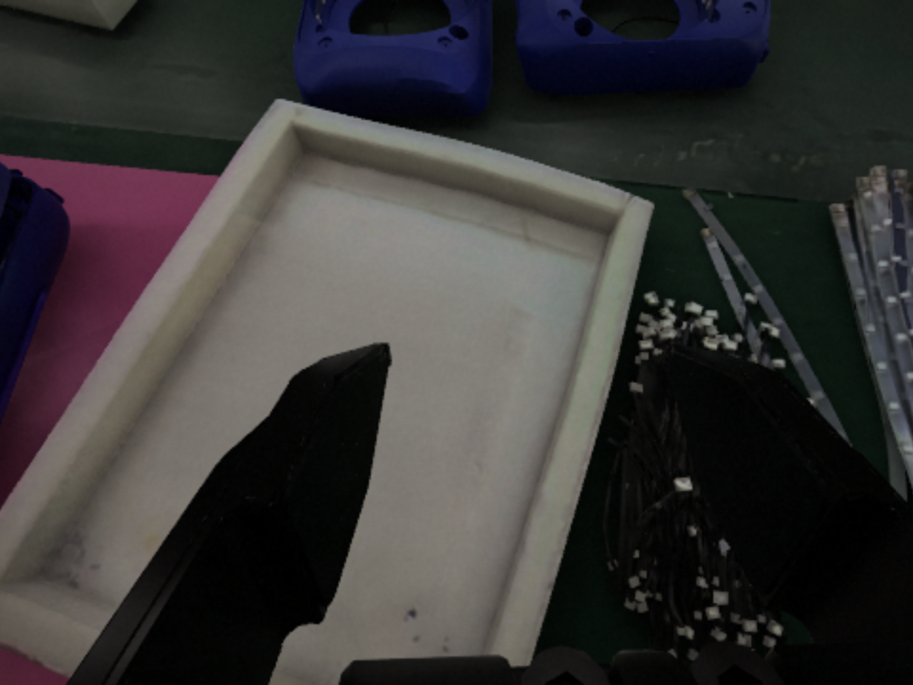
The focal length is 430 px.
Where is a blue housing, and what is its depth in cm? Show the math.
Location: (358, 78)
Opposite edges: (293, 58), (492, 58)
Size in the image = 492 − 293 = 199 px
Real size ≈ 16.5 cm
Depth = focal length × real size / size in the image = 430 × 16.5 / 199 = 35.7 cm
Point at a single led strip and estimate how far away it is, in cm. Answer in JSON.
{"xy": [761, 293], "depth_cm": 32.2}
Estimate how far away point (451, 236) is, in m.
0.32
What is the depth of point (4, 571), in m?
0.22
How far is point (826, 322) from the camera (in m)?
0.32
